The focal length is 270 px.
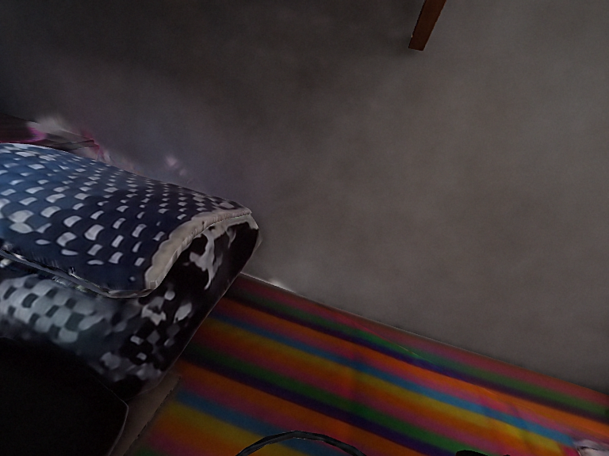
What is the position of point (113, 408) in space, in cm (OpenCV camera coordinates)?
(-25.3, 23.9, 35.5)

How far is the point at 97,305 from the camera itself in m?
0.364

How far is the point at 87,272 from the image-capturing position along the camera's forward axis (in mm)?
325

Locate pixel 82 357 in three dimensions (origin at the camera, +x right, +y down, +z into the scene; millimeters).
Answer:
(-297, 174, 359)

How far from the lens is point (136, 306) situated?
1.299 feet

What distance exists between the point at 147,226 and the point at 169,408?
27.7cm

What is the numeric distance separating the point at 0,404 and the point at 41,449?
0.222 feet

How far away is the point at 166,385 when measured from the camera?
42.4 centimetres

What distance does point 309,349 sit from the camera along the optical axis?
0.551 m

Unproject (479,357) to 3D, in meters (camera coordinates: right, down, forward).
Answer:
(0.407, 0.302, 0.623)

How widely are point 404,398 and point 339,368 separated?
12.7 cm

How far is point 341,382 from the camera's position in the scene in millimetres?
500

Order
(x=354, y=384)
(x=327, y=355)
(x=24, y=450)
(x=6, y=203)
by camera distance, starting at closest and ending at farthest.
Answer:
(x=24, y=450), (x=6, y=203), (x=354, y=384), (x=327, y=355)

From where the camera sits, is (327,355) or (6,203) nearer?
(6,203)

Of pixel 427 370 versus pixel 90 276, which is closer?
pixel 90 276

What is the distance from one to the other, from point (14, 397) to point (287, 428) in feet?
1.124

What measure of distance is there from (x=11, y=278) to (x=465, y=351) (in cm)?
86.2

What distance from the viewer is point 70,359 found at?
0.353 meters

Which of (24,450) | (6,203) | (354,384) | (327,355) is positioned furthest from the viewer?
(327,355)

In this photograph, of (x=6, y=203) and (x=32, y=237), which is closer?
(x=32, y=237)

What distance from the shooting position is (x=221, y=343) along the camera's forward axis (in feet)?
1.694

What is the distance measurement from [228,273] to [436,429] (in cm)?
47.7

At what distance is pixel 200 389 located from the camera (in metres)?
0.436
